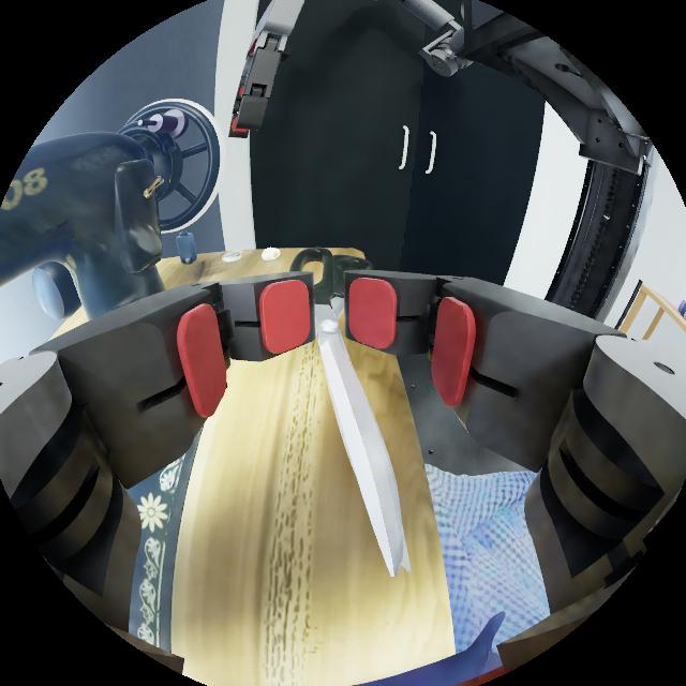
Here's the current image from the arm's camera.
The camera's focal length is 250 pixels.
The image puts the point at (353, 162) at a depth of 63 cm.
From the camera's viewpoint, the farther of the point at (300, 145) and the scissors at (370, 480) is the point at (300, 145).
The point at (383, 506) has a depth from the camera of 8 cm.
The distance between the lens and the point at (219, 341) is 8 cm.
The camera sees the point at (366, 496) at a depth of 8 cm.
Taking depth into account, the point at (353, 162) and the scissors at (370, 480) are 81 cm apart.
